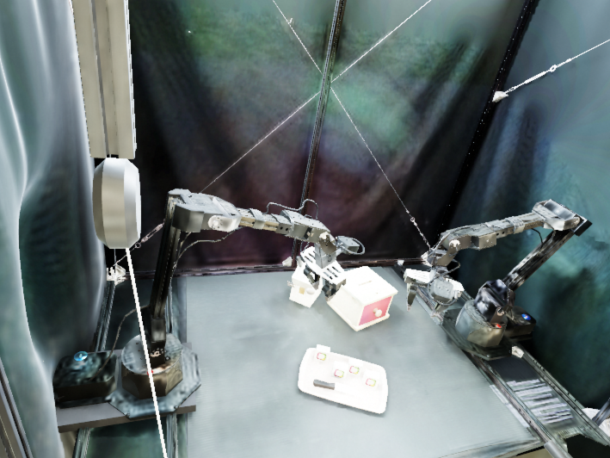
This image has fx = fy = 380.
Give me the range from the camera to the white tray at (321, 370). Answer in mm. 986
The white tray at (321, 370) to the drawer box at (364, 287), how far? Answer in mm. 297
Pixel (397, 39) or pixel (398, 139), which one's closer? pixel (397, 39)
